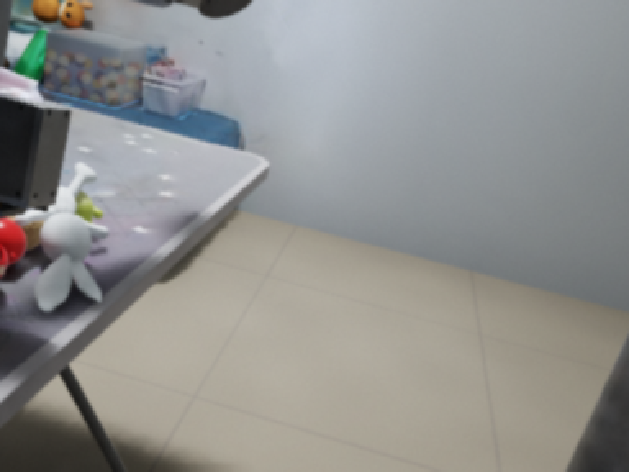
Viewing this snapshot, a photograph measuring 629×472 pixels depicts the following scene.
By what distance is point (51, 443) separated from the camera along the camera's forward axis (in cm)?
142.0

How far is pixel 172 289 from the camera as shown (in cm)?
217.5

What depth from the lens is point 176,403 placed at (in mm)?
1637

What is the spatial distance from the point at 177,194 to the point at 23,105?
443mm

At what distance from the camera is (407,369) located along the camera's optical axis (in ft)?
6.66

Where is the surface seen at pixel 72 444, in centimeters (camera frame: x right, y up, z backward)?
(-54.0, -46.7, -143.0)

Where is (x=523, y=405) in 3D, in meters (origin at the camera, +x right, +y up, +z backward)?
(0.626, -0.509, -1.987)

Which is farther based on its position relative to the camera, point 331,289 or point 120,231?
point 331,289

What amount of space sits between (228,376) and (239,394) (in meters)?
0.08

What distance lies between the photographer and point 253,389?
1.76 m

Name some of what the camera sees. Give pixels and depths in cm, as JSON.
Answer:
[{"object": "white plush rabbit", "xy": [59, 245], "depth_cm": 64.1}]

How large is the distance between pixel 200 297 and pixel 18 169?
1.68 metres

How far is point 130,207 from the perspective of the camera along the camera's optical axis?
857 millimetres

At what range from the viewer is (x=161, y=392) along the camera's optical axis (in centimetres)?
166.5

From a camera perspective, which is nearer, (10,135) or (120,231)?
(10,135)

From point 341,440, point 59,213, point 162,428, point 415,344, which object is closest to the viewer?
point 59,213

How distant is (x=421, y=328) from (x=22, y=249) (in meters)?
1.82

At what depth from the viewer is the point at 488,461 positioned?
170.7cm
